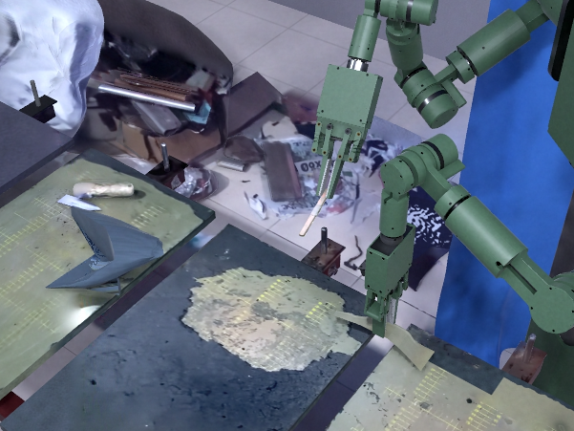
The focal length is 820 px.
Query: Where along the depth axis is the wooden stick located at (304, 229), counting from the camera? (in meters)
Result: 1.41 m.
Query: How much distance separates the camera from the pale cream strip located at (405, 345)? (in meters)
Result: 1.48 m.
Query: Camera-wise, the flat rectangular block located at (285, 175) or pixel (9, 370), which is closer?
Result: Pixel (9, 370).
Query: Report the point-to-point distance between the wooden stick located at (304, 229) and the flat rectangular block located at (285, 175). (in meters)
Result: 1.92 m.
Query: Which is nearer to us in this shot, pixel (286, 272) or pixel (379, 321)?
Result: Pixel (379, 321).
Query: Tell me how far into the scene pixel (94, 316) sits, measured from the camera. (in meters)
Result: 1.62 m.
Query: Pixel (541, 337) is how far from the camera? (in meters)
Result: 1.71 m.
